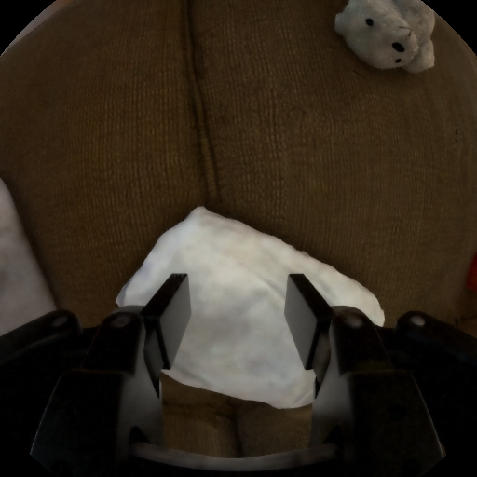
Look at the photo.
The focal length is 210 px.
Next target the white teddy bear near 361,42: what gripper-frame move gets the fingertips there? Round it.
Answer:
10 cm right, 18 cm up, 4 cm forward.
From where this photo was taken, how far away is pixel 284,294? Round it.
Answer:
About 12 cm.
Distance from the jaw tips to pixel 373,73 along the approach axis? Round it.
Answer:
About 6 cm.
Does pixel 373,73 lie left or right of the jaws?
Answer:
Right.
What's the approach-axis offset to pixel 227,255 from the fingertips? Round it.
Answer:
About 3 cm.
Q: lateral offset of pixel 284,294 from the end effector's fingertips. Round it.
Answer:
3 cm right.
